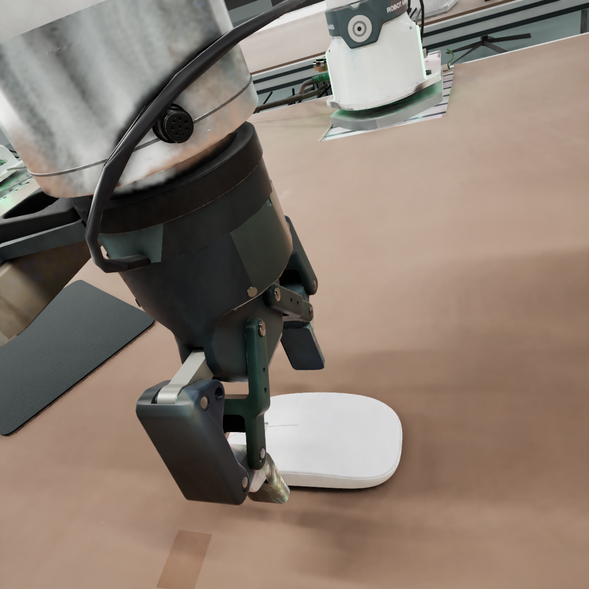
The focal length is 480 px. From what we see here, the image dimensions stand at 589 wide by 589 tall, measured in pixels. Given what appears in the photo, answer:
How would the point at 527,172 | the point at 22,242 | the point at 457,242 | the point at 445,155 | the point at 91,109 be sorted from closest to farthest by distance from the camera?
the point at 91,109, the point at 22,242, the point at 457,242, the point at 527,172, the point at 445,155

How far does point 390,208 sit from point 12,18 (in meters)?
0.43

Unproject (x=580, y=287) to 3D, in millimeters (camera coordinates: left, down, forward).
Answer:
(-203, -5, 339)

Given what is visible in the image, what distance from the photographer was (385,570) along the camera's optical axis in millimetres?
229

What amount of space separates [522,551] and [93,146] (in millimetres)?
243

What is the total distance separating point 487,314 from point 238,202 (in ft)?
0.79

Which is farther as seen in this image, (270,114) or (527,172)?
(270,114)

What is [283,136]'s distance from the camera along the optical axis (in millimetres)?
854

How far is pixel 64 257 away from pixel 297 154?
58.5 centimetres

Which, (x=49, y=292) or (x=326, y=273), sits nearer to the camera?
(x=49, y=292)

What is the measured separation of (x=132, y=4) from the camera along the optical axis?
0.13 m

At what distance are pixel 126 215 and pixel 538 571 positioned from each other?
0.23m

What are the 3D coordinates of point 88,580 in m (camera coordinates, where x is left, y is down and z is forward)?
(0.118, 0.164, 0.273)

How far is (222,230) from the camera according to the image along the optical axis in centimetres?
17.3

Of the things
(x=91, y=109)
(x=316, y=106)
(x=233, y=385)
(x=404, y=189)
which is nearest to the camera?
(x=91, y=109)

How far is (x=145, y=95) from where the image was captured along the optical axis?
137 mm

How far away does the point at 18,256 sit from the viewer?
0.20m

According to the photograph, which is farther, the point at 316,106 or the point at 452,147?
the point at 316,106

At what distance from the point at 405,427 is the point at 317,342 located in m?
0.07

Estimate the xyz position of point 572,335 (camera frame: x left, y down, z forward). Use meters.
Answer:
(-0.179, 0.026, 0.307)

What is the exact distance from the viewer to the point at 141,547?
280mm

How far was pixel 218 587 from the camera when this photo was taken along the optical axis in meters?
0.25

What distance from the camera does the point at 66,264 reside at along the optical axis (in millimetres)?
220
